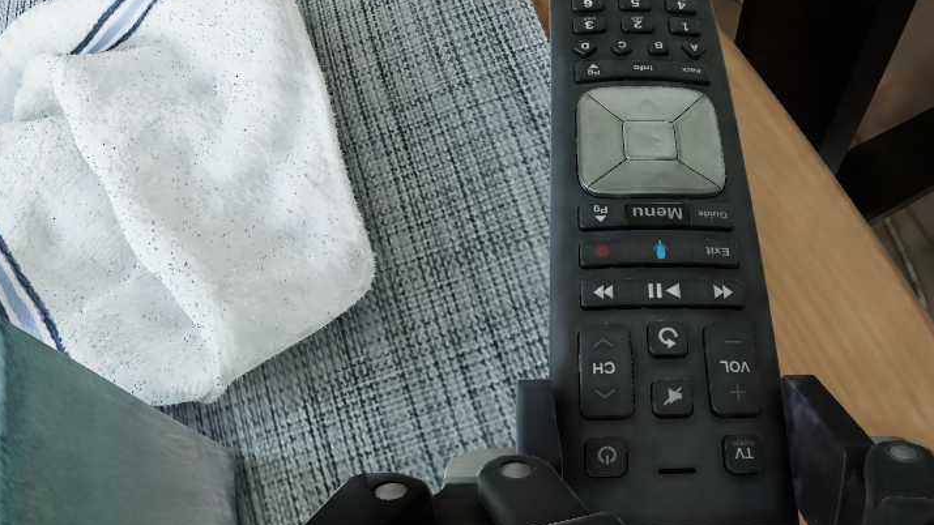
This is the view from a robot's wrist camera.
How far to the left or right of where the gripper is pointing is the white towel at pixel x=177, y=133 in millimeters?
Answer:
152 millimetres to the left
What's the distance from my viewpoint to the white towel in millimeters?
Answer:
270 millimetres
